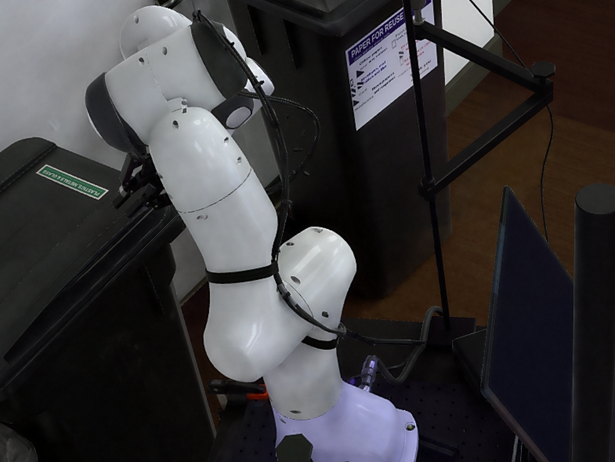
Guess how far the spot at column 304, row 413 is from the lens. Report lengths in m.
1.47
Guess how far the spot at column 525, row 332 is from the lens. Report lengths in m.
1.39
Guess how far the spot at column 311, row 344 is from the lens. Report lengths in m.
1.43
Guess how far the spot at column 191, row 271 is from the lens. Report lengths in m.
3.04
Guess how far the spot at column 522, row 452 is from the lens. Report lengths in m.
1.61
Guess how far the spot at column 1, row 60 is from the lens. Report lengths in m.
2.25
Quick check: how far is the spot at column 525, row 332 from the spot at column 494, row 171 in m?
1.90
